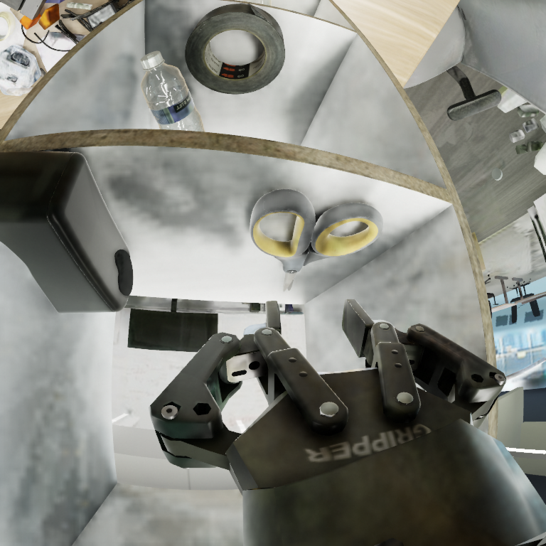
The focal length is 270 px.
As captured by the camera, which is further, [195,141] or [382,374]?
[195,141]

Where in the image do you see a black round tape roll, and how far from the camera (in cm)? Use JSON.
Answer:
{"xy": [205, 60], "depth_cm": 25.9}

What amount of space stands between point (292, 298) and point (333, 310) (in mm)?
75

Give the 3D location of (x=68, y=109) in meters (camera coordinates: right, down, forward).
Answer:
(-0.167, -0.134, 0.143)

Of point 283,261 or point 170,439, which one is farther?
point 283,261

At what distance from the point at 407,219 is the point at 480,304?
0.079 meters

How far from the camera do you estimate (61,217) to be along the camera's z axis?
87 millimetres

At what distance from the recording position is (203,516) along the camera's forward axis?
0.211 meters

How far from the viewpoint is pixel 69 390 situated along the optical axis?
0.603 ft

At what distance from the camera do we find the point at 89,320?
245 mm

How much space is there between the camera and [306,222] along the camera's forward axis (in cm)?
14.8

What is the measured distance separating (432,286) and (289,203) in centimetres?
11.8

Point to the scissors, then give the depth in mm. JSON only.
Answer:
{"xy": [291, 257], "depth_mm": 205}

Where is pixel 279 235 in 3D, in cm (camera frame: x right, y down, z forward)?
(0.5, -2.7, 19.5)

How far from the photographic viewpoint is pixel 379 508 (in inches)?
1.05

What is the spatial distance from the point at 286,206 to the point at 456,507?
134 millimetres

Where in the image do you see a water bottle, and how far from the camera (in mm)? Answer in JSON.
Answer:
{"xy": [159, 93], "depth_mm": 282}

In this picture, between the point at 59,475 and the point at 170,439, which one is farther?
the point at 59,475

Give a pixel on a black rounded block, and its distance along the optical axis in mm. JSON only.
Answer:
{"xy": [72, 256], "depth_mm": 107}

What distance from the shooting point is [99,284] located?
0.457 feet

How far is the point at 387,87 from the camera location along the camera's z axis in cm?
20.7
